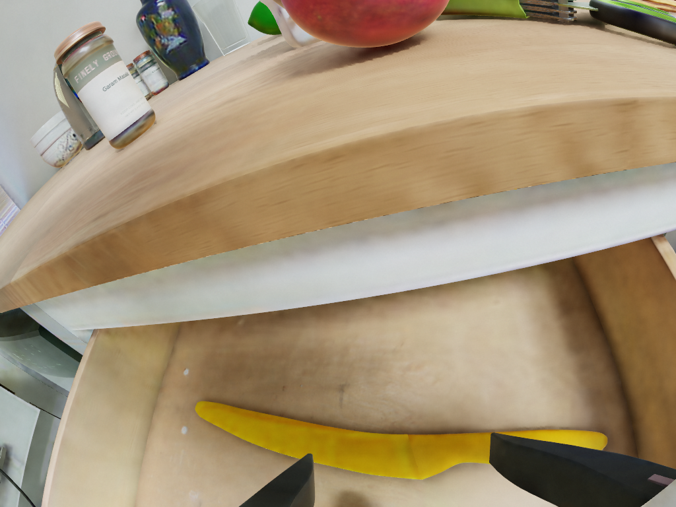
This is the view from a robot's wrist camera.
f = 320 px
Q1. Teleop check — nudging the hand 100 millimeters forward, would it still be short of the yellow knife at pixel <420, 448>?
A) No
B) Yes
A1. A

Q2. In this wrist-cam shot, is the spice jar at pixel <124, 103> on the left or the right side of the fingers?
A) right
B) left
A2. B

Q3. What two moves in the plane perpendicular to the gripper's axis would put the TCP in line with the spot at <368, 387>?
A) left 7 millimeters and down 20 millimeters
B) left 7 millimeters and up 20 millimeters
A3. B

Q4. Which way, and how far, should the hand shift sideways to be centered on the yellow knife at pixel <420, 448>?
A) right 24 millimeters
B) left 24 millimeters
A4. A

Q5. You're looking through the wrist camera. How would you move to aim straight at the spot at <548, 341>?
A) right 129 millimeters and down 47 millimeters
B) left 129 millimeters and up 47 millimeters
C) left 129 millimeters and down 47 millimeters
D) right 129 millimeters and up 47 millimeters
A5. D

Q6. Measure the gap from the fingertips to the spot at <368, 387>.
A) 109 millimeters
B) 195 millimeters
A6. A

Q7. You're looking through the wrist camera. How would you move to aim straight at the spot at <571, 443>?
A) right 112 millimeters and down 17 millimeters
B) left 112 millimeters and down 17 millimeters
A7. A

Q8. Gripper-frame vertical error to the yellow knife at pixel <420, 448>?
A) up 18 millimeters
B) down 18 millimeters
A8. B

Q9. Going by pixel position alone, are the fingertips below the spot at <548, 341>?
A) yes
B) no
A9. A

